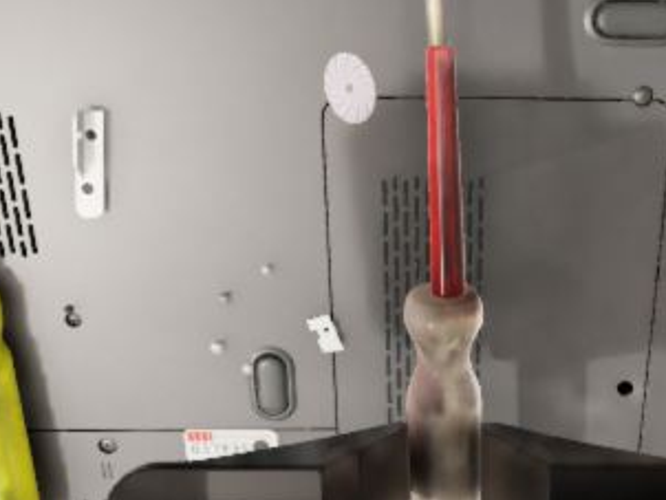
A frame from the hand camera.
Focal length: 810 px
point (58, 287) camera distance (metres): 0.214
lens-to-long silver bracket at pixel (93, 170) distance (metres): 0.200
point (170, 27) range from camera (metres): 0.187
